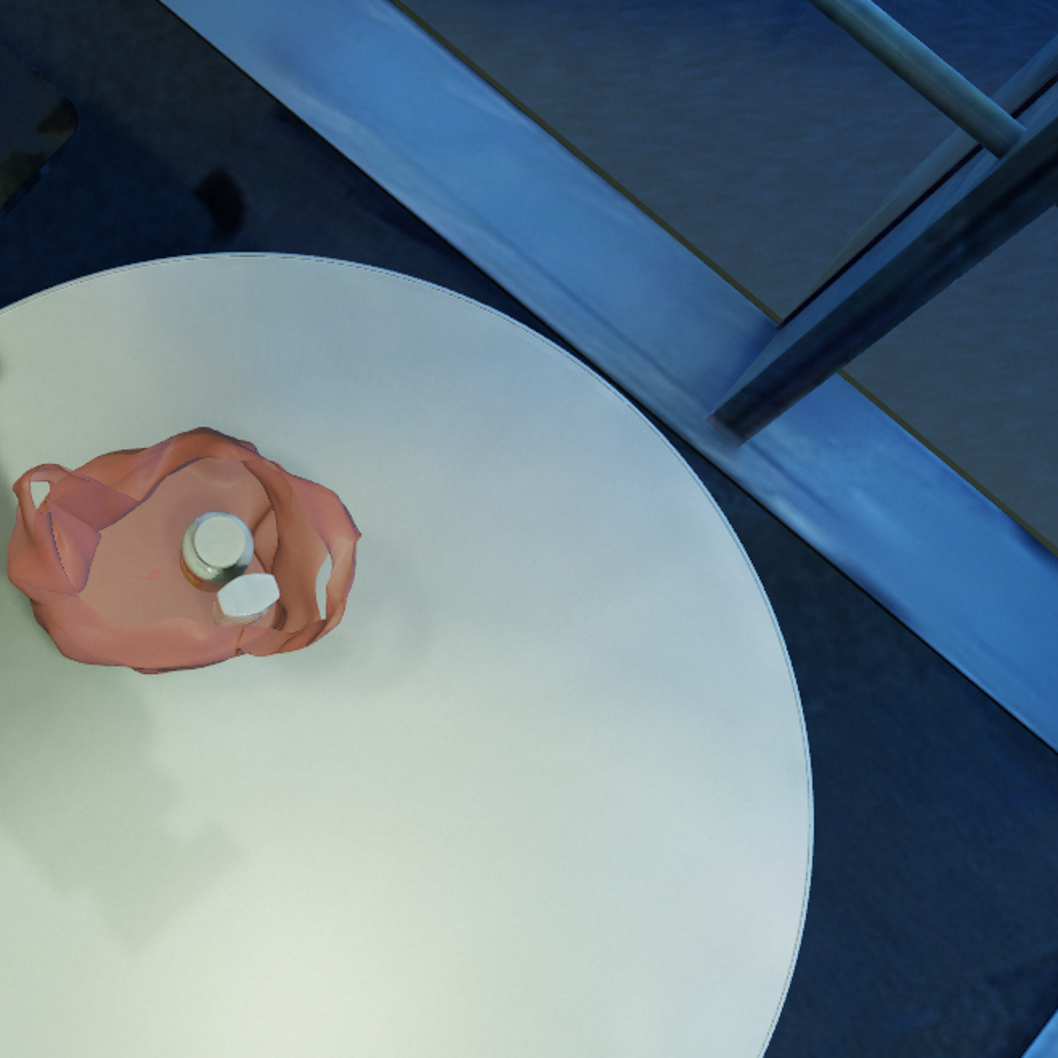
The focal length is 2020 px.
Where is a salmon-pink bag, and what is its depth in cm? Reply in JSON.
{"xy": [93, 519], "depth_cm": 155.4}
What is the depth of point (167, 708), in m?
1.620
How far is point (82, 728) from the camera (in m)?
1.613
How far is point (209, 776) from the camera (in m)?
1.617
